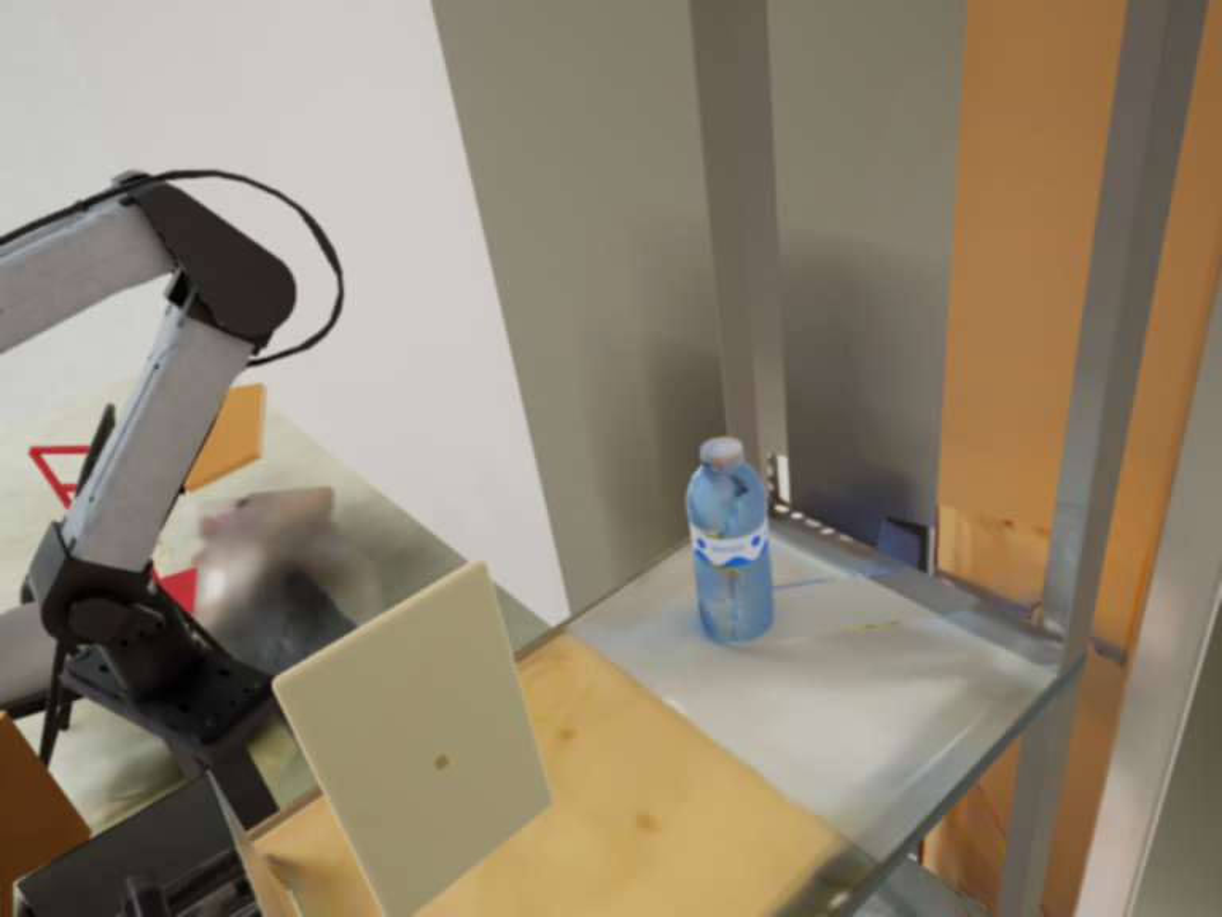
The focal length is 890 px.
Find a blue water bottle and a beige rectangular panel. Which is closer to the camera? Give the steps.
Blue water bottle: at (740, 565), depth: about 64.4 cm
Beige rectangular panel: at (433, 734), depth: about 25.7 cm
Depths: 25.7 < 64.4
Closer to the camera: beige rectangular panel
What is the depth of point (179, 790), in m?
0.533
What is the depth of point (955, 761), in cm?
57.1
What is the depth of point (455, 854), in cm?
28.0
